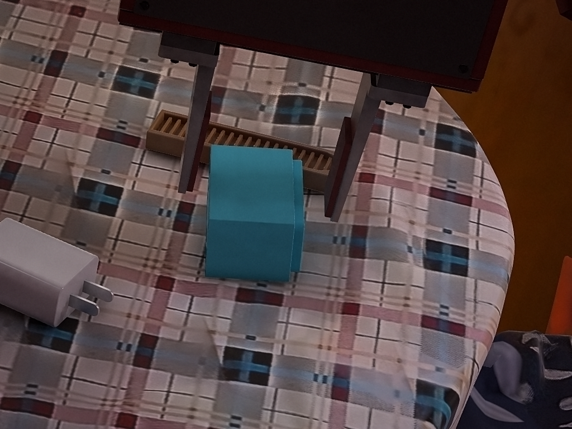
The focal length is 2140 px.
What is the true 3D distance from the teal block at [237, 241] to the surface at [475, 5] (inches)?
Approximately 6.0 in
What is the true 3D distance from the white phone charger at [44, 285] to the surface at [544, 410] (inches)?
Approximately 11.7 in
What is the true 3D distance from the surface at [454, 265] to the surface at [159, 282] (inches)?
Approximately 5.6 in
